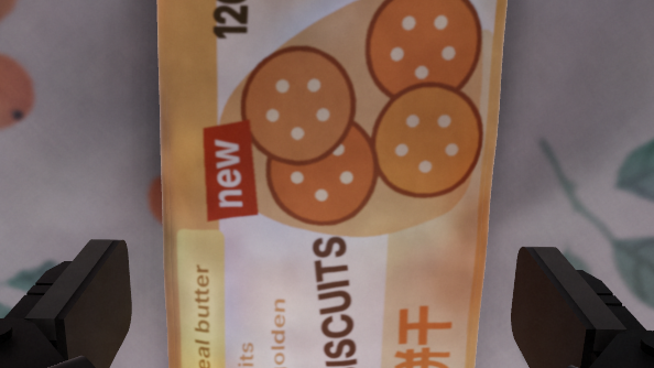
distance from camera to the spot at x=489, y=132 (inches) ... 5.8
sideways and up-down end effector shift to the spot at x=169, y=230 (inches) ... left: 1.4 / up: 0.3
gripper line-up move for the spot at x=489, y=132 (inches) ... right: 1.5 / up: 1.2
